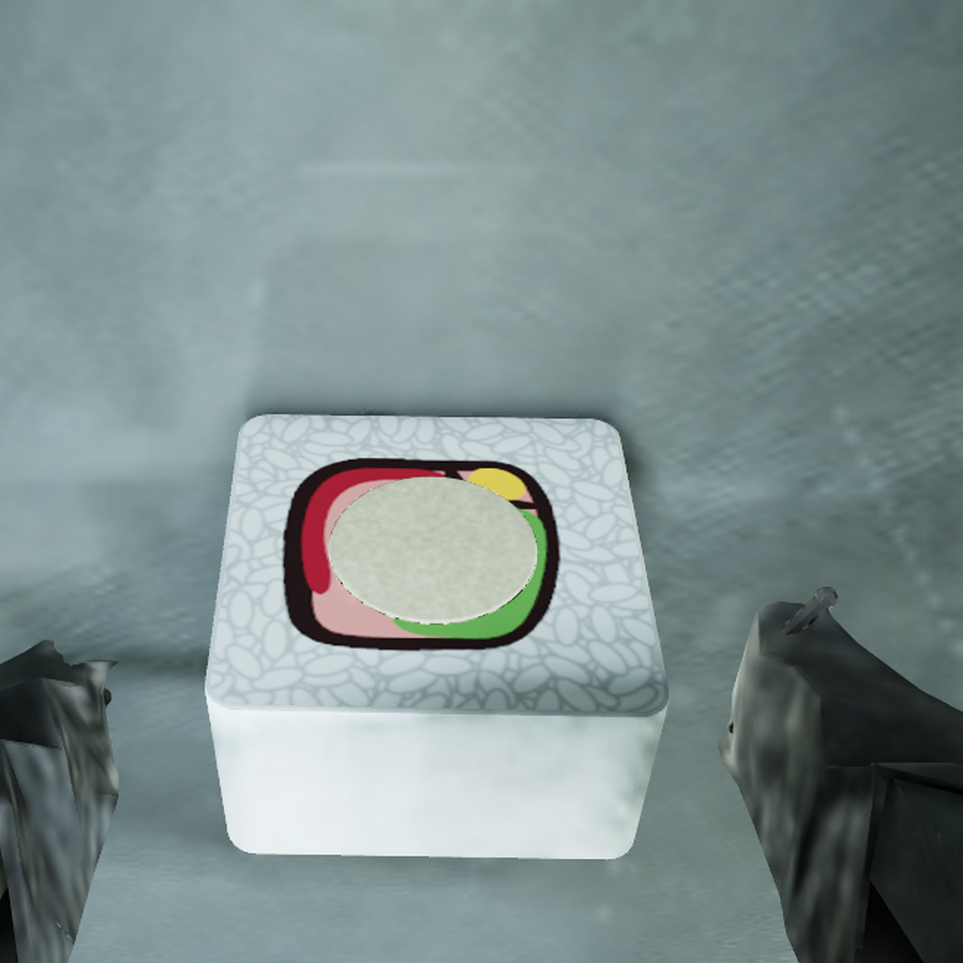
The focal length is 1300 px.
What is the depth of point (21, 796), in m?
0.097
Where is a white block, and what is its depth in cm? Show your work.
Pixel: (467, 684)
Opposite edges: (212, 633), (658, 639)
Span in the image = √((658 − 212)² + (639 − 633)²) = 446 px
Actual span ≈ 3.7 cm
Distance from the camera = focal length × actual span / span in the image = 1300 × 3.7 / 446 = 10.8 cm
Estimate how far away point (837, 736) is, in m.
0.098
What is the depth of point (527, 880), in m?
0.194
